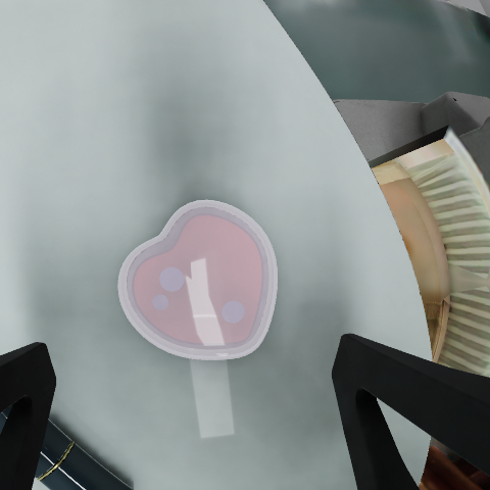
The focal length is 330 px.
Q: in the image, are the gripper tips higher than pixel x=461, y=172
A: no
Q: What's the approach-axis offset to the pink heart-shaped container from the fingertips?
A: roughly 32 millimeters
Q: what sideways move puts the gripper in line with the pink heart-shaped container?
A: 10 millimeters to the right
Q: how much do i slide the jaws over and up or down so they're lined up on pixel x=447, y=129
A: 191 millimeters to the right, 73 millimeters up
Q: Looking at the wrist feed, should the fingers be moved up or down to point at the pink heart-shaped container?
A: up
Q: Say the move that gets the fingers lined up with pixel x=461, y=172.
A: 209 millimeters to the right, 42 millimeters up
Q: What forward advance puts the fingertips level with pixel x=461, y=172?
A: roughly 140 millimeters
